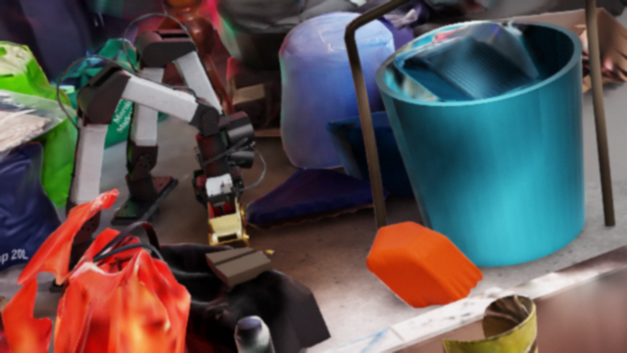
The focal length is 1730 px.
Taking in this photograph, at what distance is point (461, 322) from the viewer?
3052 millimetres

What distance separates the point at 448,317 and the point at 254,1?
1.39m

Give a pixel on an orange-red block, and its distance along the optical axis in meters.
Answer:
(401,250), 3.487 meters

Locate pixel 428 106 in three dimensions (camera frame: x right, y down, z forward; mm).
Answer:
(232, -141, 3480)

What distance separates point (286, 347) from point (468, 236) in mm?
475

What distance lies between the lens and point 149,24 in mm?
5006

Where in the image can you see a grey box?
[247, 264]

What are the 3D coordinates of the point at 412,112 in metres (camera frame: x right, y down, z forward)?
(0.203, -0.131, 3.521)

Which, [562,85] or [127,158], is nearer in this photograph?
[562,85]

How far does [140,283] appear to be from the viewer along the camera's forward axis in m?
3.19

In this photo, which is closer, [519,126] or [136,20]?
[519,126]

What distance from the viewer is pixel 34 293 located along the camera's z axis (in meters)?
3.46

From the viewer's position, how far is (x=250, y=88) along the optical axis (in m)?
4.44

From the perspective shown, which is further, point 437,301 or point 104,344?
point 437,301

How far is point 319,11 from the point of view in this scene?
417.8 centimetres

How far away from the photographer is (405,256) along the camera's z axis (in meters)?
3.48

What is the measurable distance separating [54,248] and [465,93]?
93.2cm

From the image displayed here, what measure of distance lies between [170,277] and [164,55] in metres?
0.78

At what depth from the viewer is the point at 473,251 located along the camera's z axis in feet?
11.99
